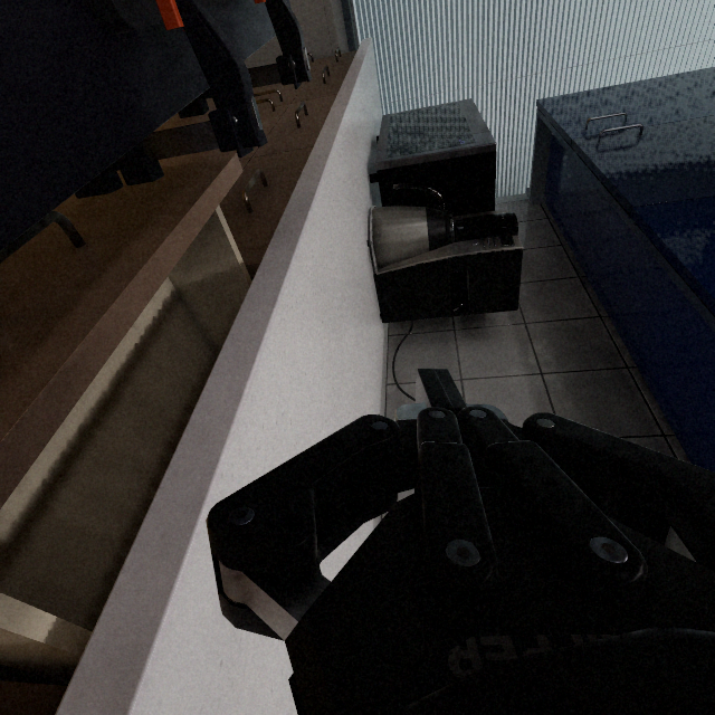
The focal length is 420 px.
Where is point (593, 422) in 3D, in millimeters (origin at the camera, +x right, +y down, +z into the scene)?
(535, 148, 942)

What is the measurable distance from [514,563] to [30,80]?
223mm

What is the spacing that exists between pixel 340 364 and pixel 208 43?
44.0 centimetres

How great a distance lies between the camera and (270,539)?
8.0 cm

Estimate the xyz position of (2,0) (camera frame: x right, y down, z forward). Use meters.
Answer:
(-0.126, -0.127, 0.148)

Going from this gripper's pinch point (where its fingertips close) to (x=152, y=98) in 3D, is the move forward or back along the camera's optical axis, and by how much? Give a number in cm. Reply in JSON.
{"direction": "forward", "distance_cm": 5.7}

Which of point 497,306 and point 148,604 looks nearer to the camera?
point 148,604

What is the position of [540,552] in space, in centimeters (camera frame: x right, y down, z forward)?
(3.5, 3.7, 8.0)

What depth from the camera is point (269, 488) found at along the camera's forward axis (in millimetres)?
94

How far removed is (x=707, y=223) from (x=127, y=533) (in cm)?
104.3

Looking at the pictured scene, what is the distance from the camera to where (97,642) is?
0.674 feet

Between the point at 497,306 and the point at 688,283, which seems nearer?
the point at 688,283

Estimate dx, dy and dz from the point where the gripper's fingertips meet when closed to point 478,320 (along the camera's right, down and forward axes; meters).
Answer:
(0.337, -0.127, 1.090)

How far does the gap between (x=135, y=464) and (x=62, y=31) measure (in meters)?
0.363

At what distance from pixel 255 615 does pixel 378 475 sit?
0.154 feet

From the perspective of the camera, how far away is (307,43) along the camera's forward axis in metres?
1.616

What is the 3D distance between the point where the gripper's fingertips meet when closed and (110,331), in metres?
0.191

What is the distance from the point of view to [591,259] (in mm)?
1260

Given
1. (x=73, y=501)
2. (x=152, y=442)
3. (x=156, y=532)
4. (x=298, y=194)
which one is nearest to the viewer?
(x=156, y=532)

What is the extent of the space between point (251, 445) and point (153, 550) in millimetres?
98

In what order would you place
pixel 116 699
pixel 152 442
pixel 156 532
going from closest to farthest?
pixel 116 699
pixel 156 532
pixel 152 442

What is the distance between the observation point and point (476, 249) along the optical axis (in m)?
0.990

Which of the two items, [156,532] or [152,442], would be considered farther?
[152,442]

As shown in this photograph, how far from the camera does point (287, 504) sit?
8.9 centimetres

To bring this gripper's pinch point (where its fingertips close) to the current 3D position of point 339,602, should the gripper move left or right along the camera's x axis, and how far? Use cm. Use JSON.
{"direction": "left", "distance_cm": 3.3}

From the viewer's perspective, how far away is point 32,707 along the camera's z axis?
0.238 m

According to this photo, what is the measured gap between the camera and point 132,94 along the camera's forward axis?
0.214 metres
